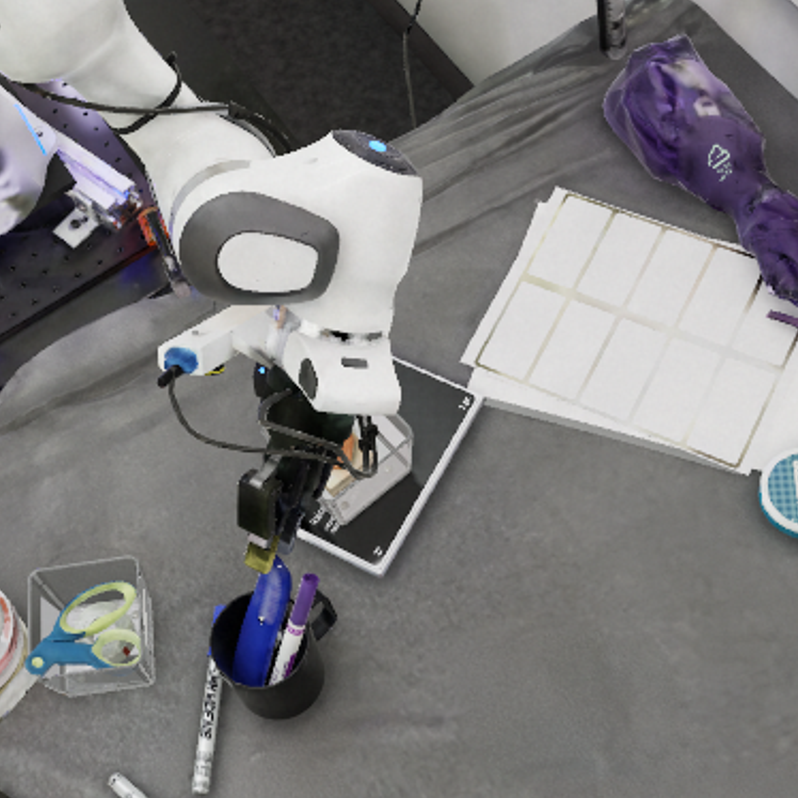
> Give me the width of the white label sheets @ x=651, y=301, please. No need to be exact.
Around 0.3 m across.
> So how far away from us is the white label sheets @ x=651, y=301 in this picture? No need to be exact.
1.5 m or so.
